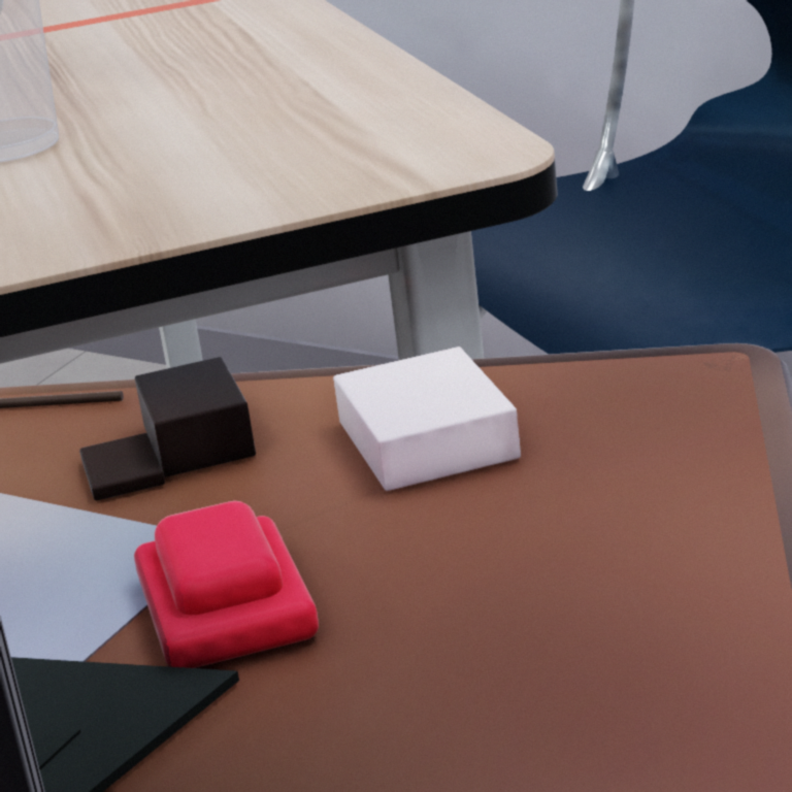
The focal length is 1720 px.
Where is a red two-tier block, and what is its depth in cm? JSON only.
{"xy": [217, 586], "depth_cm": 45.8}
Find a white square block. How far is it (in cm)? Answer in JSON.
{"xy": [439, 416], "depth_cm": 53.8}
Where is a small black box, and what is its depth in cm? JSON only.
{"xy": [187, 434], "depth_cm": 55.7}
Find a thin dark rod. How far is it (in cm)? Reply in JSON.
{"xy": [21, 402], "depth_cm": 62.3}
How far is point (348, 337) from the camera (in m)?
2.382
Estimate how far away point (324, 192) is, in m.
0.865
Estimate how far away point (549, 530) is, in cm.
50.3
